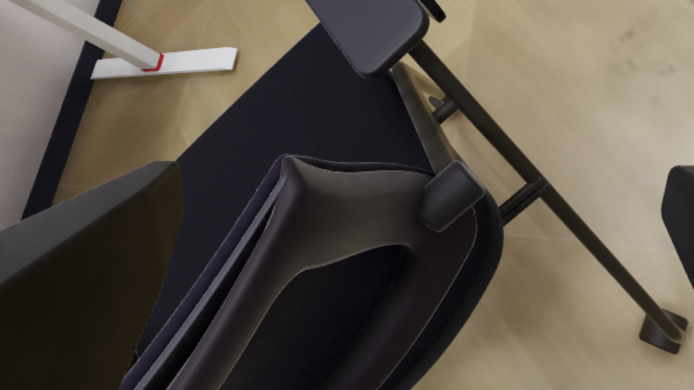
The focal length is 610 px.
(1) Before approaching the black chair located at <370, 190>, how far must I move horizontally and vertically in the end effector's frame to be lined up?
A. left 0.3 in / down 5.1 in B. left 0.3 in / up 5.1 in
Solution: A
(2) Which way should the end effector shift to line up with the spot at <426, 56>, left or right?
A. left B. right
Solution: B
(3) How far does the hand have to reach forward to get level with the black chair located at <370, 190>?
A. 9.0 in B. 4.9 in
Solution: A
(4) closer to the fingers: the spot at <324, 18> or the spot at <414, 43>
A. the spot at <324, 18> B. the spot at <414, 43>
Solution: B
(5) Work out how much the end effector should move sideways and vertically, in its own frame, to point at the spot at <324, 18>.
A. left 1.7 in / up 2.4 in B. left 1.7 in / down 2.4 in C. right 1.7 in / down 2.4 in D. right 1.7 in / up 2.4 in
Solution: B
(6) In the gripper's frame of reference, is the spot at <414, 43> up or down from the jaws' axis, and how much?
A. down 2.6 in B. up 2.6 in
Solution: A
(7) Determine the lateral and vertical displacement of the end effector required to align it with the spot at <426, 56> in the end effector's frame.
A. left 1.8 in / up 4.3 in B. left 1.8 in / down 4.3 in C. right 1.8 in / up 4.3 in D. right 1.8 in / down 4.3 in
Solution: D
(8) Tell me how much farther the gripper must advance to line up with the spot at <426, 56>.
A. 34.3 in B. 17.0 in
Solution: B
